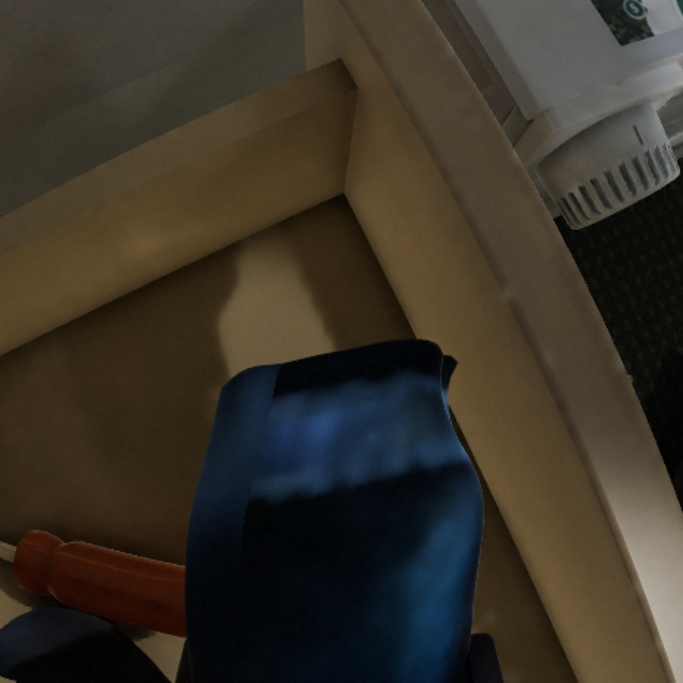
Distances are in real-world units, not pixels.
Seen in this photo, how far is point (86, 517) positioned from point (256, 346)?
0.110 m

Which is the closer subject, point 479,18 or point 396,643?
point 396,643

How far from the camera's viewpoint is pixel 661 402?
2.635ft

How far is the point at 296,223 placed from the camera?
23.9cm

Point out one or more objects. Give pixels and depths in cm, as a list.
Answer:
- thermostat knob (626, 172): 20.3 cm
- screwdriver (71, 583): 19.8 cm

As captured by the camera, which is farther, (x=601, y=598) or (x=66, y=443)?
(x=66, y=443)

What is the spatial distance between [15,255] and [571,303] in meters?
0.147

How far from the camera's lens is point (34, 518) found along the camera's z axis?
0.746 feet

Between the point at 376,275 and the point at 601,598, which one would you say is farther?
the point at 376,275

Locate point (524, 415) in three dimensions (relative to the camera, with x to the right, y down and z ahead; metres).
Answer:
(0.048, 0.020, 0.145)

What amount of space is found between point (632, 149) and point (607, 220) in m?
0.695

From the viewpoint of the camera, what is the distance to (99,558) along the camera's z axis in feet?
0.676

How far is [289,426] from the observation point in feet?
0.378

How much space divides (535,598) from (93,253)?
232 millimetres

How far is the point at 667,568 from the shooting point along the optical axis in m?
0.117

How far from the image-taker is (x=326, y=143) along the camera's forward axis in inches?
6.89

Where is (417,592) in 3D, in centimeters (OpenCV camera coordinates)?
(1.3, 4.5, 9.4)

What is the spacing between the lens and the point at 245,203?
196 millimetres
